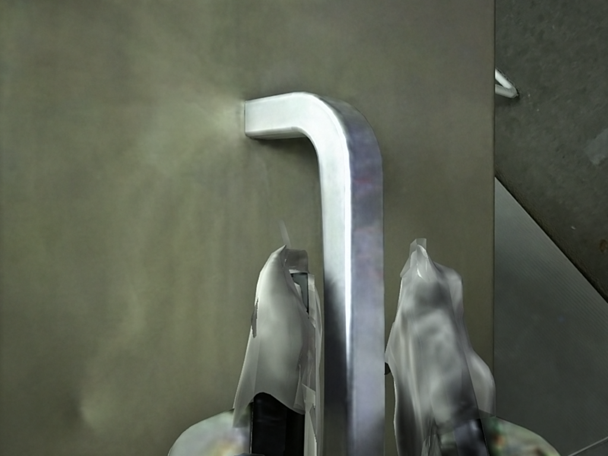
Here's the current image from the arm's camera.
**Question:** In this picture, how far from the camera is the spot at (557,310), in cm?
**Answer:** Somewhere near 95.4 centimetres.

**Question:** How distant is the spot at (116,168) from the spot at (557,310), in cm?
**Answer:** 94.5 centimetres

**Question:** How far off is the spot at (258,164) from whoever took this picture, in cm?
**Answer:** 13.6 centimetres or so.

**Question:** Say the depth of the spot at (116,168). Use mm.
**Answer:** Approximately 114 millimetres.

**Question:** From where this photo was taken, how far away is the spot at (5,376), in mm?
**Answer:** I'd say 102 millimetres.

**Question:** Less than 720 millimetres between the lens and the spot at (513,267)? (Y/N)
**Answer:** N

